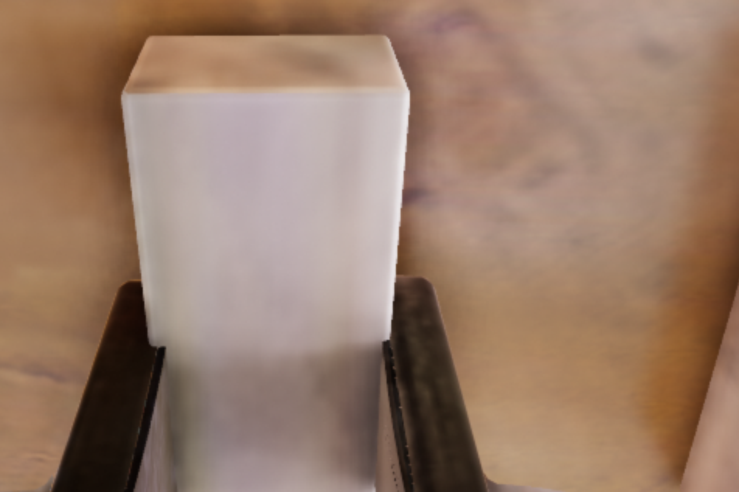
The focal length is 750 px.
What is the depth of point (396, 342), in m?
0.075
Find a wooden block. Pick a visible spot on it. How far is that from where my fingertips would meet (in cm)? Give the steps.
Where the fingertips would meet: at (272, 336), depth ≈ 9.1 cm
Wooden block: at (272, 152), depth ≈ 6.5 cm
Forward = object depth - fingertip depth = 6.5 - 9.1 = -2.6 cm
Right of the fingertips ≈ 0.0 cm
Down from the fingertips ≈ -2.3 cm
Straight-line distance = √(forward² + right² + down²) = √((-2.6)² + 0.0² + (-2.3)²) = 3.5 cm
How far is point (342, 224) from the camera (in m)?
0.069
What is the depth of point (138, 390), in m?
0.070
